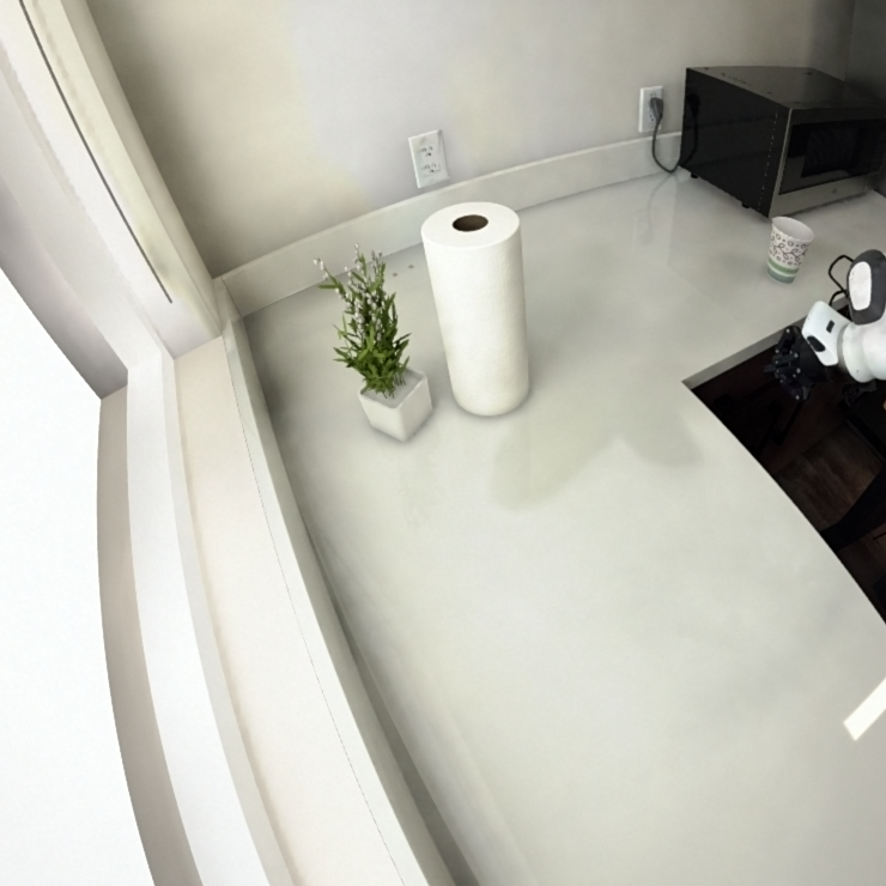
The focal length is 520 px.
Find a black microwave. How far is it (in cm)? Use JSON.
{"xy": [775, 128], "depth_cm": 77.4}
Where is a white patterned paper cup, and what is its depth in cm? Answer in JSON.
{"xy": [788, 248], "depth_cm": 76.0}
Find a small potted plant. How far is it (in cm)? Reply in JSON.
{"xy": [386, 396], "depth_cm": 71.0}
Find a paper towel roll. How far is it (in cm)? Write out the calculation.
Pixel: (492, 347)
Edge pixels: (438, 317), (525, 300)
Size in pixels = sqrt((525 - 438)^2 + (317 - 300)^2) = 89 px
Real size: about 11.1 cm
Distance = focal length * real size / size in pixels = 520 * 11.1 / 89 = 64.9 cm
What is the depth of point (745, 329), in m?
0.772
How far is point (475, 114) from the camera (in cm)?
89.3
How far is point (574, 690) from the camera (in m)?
0.510
